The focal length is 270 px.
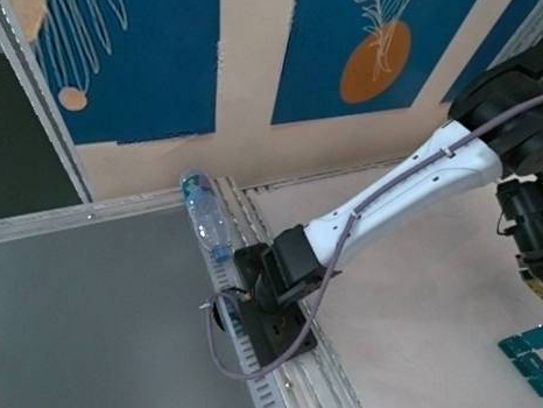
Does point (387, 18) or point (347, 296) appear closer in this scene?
point (347, 296)

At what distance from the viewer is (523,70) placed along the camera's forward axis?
295mm

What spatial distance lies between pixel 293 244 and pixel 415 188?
152 millimetres

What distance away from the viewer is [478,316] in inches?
21.06

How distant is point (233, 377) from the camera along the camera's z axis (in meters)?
0.31

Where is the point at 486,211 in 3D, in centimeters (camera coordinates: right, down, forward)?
(54.3, 3.0, 75.9)

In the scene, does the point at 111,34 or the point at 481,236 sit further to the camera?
the point at 481,236

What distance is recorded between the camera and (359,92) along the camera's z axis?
0.66 meters

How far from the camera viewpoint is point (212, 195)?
52.4 centimetres

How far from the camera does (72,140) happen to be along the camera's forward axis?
428 mm

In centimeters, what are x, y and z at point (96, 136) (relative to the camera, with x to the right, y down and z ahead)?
(-30.7, -11.1, 44.3)

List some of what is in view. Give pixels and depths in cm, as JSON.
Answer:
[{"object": "clear plastic water bottle", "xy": [217, 232], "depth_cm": 46.7}, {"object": "teal pill organizer", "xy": [516, 351], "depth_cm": 49.8}]

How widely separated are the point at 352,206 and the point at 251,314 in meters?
0.24

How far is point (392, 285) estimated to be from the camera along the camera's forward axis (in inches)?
21.37

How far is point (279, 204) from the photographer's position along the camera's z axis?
24.81 inches

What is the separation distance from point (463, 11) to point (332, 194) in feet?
1.45

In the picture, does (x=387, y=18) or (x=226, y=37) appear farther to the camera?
(x=387, y=18)

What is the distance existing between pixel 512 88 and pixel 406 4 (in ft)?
1.23
